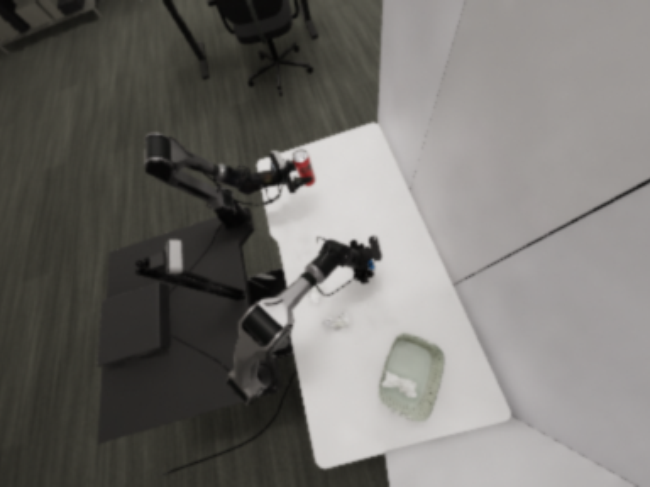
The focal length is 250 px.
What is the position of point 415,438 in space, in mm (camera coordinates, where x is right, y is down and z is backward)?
(266, 573, -737)

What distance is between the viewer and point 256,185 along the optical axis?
84.6 cm

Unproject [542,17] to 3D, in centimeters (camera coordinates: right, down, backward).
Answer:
(27.5, -28.6, -31.4)

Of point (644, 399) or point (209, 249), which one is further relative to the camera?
point (209, 249)

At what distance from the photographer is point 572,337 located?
425 mm

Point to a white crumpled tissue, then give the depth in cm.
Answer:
(391, 383), 77.6 cm

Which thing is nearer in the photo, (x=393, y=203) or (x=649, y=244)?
(x=649, y=244)

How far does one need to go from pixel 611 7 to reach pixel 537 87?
0.103 m

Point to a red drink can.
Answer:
(302, 159)

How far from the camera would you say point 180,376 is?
889 millimetres

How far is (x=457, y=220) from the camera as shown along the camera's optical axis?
0.693 meters

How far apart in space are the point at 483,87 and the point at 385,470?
5.601ft

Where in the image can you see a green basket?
(422, 369)

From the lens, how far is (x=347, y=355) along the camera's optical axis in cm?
84.1

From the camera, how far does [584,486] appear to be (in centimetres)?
41.9

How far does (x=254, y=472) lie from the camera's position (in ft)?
4.614

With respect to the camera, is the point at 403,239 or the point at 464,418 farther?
the point at 403,239

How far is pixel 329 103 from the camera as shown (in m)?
2.246

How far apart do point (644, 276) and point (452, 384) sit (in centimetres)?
61.5

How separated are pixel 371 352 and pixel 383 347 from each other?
43 mm
